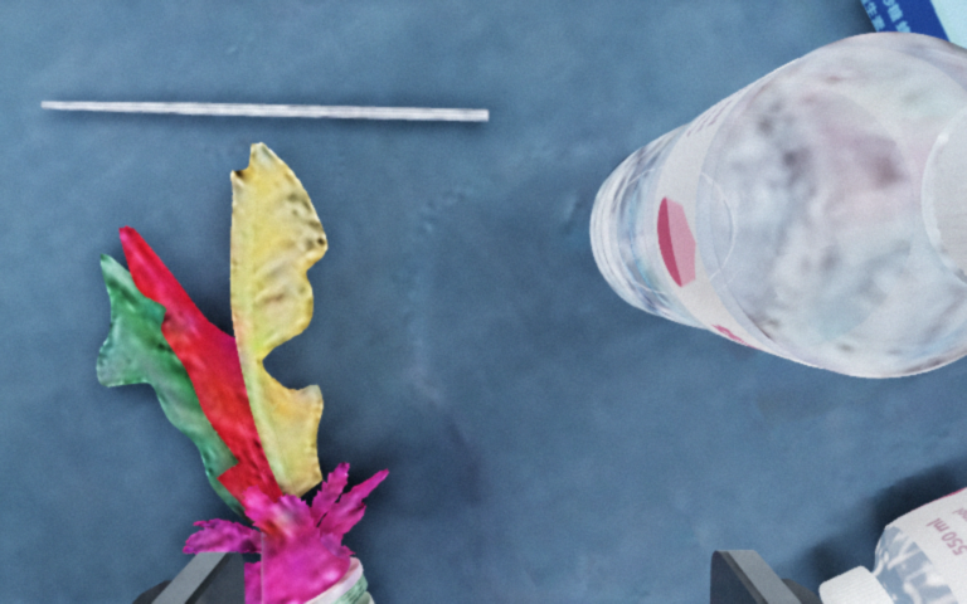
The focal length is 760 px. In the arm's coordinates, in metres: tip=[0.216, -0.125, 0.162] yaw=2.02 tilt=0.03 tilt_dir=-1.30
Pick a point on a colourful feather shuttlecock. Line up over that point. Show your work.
Colourful feather shuttlecock: at (251, 452)
Spot straight below the gripper: (493, 405)
Gap right in the image ~ -0.092 m
Gap up in the image ~ -0.013 m
Image right, in the arm's axes = (cos(yaw), sin(yaw)) = (cos(2.02), sin(2.02)) = (-0.434, 0.901)
Image up, in the arm's axes = (-sin(yaw), cos(yaw)) = (-0.901, -0.434)
Move = gap right * image right + gap up * image up = -0.092 * (-0.434, 0.901) + (-0.013) * (-0.901, -0.434) = (0.052, -0.077) m
New position = tip + move = (0.216, -0.125) + (0.052, -0.077) = (0.268, -0.202) m
Length of the move = sqrt(0.052**2 + (-0.077)**2) = 0.093 m
Lined up before the move (within 0.02 m)? 0.093 >= 0.02, so no
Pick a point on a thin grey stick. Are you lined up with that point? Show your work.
Thin grey stick: at (155, 106)
Spot straight below the gripper: (493, 405)
Gap right in the image ~ -0.133 m
Gap up in the image ~ 0.121 m
Image right, in the arm's axes = (cos(yaw), sin(yaw)) = (cos(2.02), sin(2.02)) = (-0.434, 0.901)
Image up, in the arm's axes = (-sin(yaw), cos(yaw)) = (-0.901, -0.434)
Move = gap right * image right + gap up * image up = -0.133 * (-0.434, 0.901) + 0.121 * (-0.901, -0.434) = (-0.051, -0.172) m
New position = tip + move = (0.216, -0.125) + (-0.051, -0.172) = (0.165, -0.297) m
Length of the move = sqrt((-0.051)**2 + (-0.172)**2) = 0.179 m
Lined up (within 0.02 m)? 0.179 >= 0.02, so no
